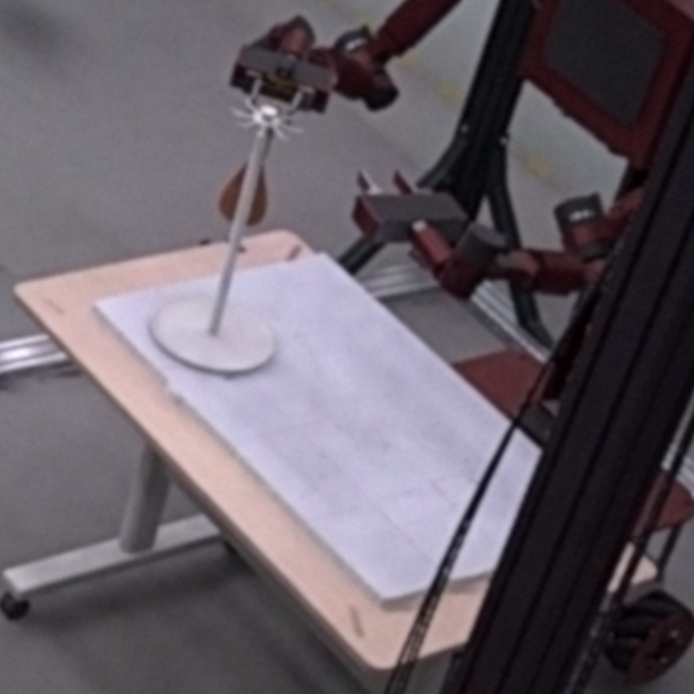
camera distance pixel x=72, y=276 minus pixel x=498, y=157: -1.4 meters
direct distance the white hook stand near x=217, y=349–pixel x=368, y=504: 0.4 meters
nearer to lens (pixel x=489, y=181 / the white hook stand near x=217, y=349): the white hook stand near x=217, y=349
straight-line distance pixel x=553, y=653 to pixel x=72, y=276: 1.9 meters
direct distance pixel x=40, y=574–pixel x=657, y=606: 1.1 meters
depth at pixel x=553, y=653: 2.5 meters
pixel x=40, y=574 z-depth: 4.4 meters
